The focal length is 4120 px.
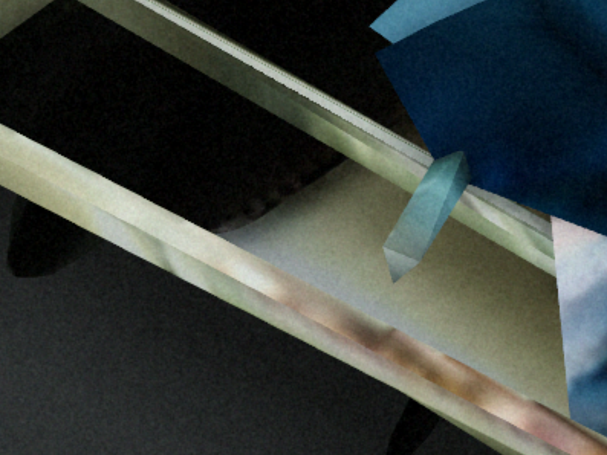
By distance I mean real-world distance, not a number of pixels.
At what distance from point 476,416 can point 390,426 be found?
1.253 m

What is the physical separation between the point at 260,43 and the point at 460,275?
0.150 feet

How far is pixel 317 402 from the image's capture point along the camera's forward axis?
1.630 m

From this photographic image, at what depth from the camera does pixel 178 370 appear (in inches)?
64.25

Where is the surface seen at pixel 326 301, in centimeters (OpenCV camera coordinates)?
(0.2, 0.7, 37.8)

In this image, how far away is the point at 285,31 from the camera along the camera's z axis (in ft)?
1.967

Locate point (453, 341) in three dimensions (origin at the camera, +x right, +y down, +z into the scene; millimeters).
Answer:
(22, 17, 606)

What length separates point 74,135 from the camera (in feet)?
1.969

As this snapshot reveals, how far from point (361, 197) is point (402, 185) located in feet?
0.657

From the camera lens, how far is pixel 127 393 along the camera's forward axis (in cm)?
163.0

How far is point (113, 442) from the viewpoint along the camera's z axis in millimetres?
1627

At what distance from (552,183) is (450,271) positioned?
0.678ft

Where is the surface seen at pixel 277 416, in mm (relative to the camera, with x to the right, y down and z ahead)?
(-10, 75, 1629)

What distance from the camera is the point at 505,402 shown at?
376 mm

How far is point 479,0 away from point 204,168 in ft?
0.627

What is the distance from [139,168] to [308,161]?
0.98 inches

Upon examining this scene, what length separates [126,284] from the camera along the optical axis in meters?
1.638

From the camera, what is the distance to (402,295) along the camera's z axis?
23.91 inches
